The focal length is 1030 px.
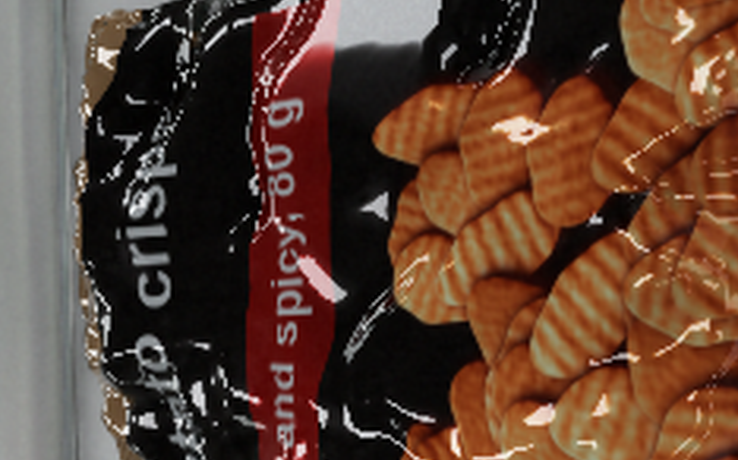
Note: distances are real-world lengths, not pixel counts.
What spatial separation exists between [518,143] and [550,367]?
0.135 feet

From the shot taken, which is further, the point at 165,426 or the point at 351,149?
the point at 165,426

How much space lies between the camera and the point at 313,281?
220 millimetres

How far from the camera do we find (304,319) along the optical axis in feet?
0.726

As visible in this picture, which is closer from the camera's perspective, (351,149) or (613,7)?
(613,7)

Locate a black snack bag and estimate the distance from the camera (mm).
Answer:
[566,222], 181 mm

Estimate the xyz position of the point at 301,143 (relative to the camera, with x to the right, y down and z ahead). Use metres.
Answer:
(-0.014, -0.018, 0.219)

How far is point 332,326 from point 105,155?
0.267 ft

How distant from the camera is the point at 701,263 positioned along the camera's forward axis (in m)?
0.172

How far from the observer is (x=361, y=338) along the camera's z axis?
0.691ft

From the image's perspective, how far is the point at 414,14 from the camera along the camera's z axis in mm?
209

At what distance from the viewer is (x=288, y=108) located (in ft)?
0.727

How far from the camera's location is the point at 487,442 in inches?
7.41

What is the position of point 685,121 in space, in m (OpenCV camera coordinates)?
(0.053, -0.018, 0.172)

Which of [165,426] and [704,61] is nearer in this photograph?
[704,61]

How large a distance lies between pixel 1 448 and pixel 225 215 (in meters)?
0.225

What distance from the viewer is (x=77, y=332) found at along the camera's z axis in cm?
43.1

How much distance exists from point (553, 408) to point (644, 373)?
0.017 metres
